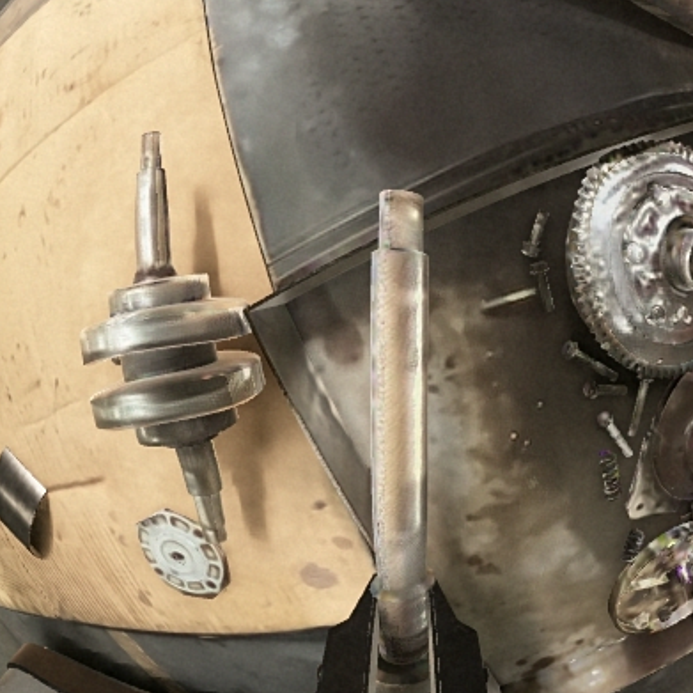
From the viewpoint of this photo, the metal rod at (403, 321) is 4 inches away.
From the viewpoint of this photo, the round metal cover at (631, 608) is 8 inches away.
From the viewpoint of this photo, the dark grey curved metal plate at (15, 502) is 11 inches away.
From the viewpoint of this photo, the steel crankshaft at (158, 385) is 6 inches away.
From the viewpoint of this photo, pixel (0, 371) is 10 inches away.
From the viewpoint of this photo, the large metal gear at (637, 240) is 6 inches away.
